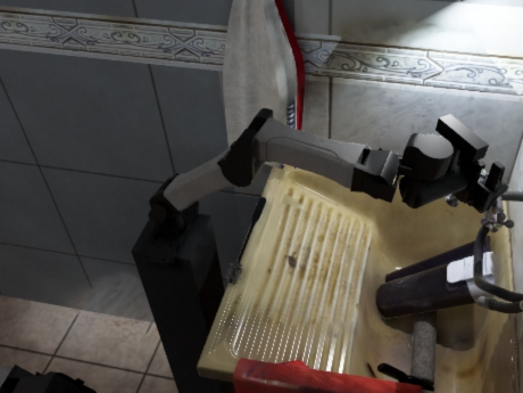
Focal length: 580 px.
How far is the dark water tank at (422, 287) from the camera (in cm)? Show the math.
Actual size ≈ 9.7 cm
Edge pixels: (420, 272), (427, 312)
Size in the image = √((427 - 420)² + (312 - 272)²) = 41 px
Distance = focal length × actual size / size in the image = 580 × 9.7 / 41 = 137.2 cm
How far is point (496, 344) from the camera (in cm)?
119.9
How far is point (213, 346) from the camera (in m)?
1.11
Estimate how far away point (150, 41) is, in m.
1.33
